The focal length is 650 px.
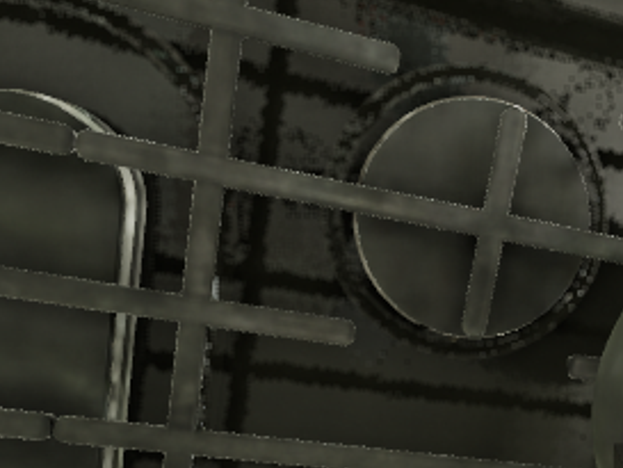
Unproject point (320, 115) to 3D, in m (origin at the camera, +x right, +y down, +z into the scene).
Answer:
(0.009, -0.051, 0.315)

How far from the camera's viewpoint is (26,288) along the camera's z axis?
0.27 metres

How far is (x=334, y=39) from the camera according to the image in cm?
25.1

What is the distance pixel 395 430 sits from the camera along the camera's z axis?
0.32m

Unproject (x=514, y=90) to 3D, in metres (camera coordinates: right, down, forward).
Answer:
(0.094, -0.067, 0.301)

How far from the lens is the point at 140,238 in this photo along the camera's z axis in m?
0.32

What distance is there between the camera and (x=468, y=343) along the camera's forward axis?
12.09 inches

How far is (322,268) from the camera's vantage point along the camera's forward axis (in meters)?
0.32

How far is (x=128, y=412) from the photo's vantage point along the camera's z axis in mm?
324

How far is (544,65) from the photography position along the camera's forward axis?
30.4 cm

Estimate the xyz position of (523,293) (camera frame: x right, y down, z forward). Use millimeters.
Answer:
(95, 25, 281)

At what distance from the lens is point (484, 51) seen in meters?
0.31

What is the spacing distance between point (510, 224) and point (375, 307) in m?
0.09
